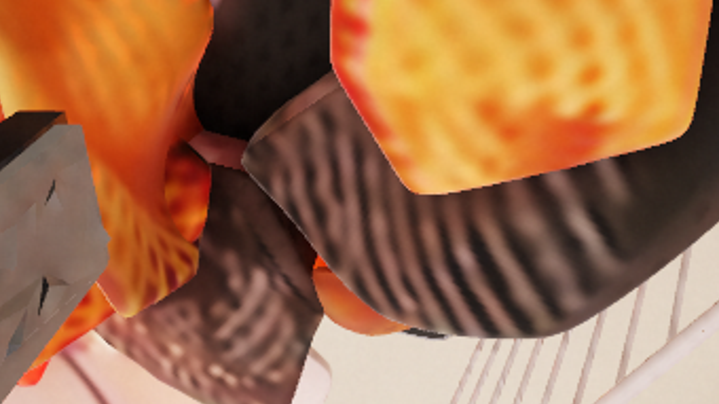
sensor-to-surface at <212, 134> distance: 239 mm.
relative depth the surface at <464, 324> wrt the surface at <643, 278>: 29 mm.
depth of the surface at <242, 187>: 225 mm.
farther item, the surface at <603, 261> vs the surface at <301, 390>: The surface at <301, 390>.
the surface at <218, 75> z distance from camera: 220 mm.
est. distance the surface at <301, 390> to the surface at <242, 187>: 151 mm.
